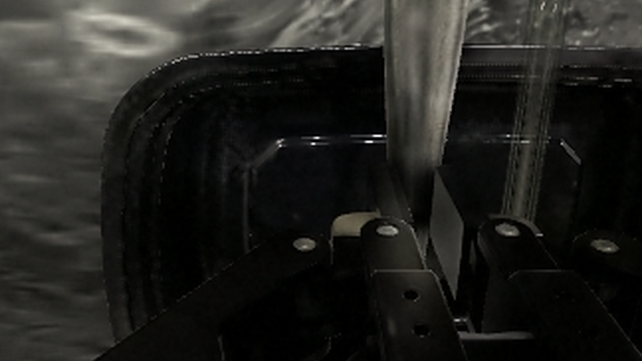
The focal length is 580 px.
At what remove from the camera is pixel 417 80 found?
15.4 centimetres

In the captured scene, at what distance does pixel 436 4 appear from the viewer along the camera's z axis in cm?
14.6

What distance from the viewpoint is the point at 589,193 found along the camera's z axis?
24.9cm

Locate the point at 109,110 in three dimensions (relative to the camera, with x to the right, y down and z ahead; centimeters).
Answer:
(-7.9, -2.7, 21.3)

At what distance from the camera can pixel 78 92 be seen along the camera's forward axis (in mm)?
209

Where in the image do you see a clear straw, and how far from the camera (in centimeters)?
(526, 189), 17.5 centimeters

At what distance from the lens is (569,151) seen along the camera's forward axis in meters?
0.238

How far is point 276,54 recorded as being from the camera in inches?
6.27

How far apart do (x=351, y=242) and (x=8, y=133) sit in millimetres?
151

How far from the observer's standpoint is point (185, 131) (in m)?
0.207

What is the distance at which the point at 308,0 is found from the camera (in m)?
0.206

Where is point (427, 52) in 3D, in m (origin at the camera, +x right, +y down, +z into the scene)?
(0.027, -0.034, 0.151)

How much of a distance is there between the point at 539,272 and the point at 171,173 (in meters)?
0.132
